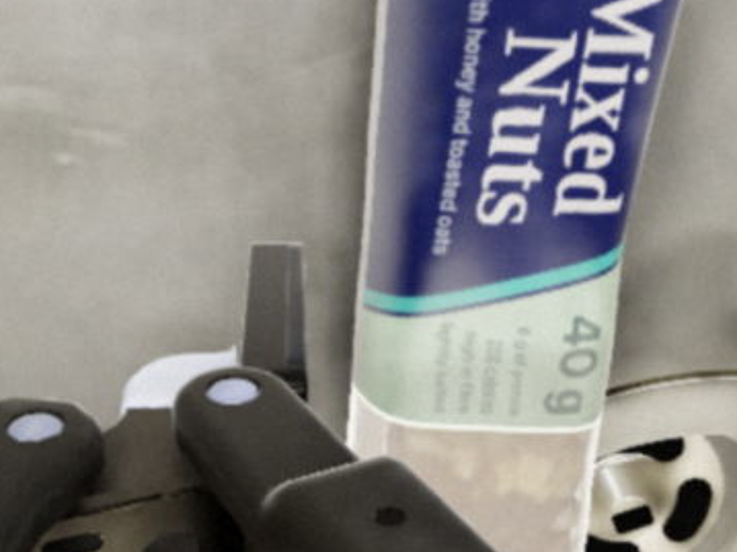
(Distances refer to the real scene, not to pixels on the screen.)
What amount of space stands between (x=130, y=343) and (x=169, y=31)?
0.152 ft

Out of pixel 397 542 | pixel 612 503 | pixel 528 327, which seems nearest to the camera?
pixel 397 542

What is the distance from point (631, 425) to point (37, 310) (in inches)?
3.61

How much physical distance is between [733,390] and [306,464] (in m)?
0.105

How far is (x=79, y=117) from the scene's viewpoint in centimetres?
16.7

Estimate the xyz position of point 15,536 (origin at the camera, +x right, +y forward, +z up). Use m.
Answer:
(-0.028, 0.101, -0.021)

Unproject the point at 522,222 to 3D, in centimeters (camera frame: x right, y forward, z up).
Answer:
(1.9, 15.7, 0.7)

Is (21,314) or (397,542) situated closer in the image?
(397,542)

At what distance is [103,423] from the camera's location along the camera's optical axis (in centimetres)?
18.6

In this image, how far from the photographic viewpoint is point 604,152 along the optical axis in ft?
0.504

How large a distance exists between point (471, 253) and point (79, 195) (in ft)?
0.179

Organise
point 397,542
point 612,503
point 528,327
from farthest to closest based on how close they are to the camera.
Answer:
point 612,503 → point 528,327 → point 397,542

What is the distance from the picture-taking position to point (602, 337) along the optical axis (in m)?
0.166

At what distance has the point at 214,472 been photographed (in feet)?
0.366

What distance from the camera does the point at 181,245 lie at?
17.6 cm

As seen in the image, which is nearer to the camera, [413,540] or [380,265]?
[413,540]

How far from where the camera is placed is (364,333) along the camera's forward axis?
173 millimetres

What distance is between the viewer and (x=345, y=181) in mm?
174

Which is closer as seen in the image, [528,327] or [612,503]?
[528,327]

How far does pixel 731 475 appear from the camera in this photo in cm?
26.2

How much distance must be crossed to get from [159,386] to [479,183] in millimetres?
48

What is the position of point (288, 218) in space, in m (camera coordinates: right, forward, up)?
(-0.011, 0.175, 0.008)

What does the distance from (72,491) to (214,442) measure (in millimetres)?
13
